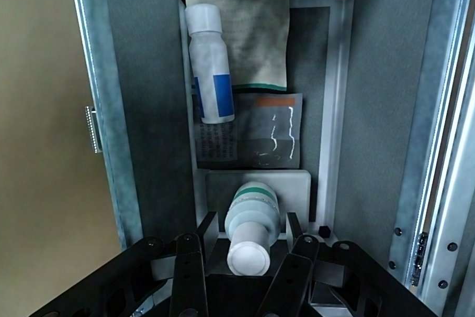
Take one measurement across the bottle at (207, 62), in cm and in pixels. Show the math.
Physical span ~ 2.8 cm
Opposite edges: (192, 65), (228, 60)
Span in the image = sqrt((228 - 192)**2 + (65 - 60)**2) = 36 px
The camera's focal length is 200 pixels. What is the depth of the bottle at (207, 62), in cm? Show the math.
Depth = focal length * physical span / span in the image = 200 * 2.8 / 36 = 15.6 cm
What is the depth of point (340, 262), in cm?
10.0
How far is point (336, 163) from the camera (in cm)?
20.5
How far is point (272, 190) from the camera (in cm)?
18.9
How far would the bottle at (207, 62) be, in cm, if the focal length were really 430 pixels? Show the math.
Depth = focal length * physical span / span in the image = 430 * 2.8 / 36 = 33.4 cm
